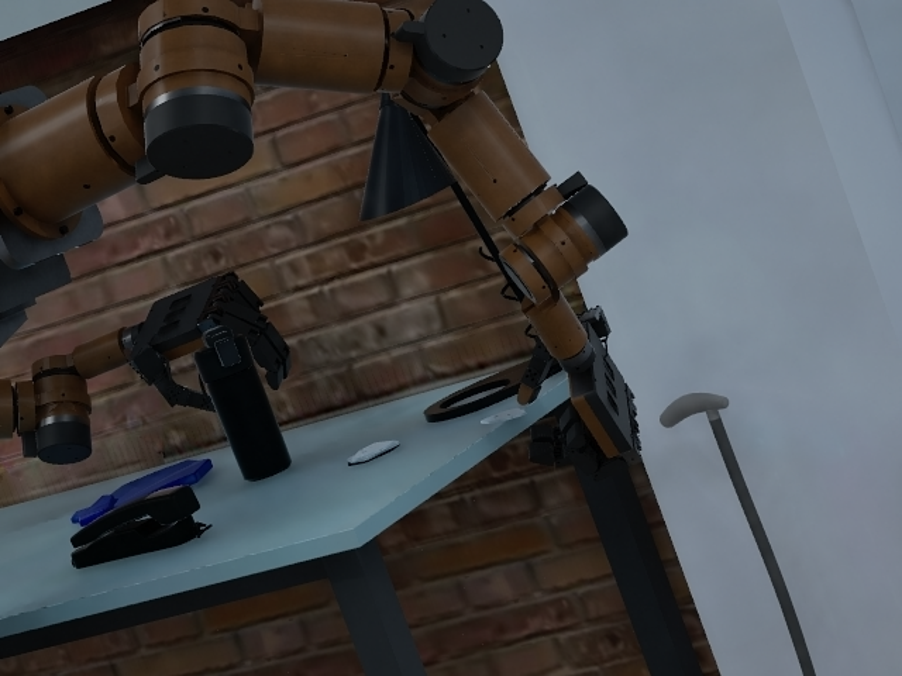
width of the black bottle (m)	0.07
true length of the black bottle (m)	0.14
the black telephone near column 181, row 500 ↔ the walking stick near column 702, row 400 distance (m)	0.67
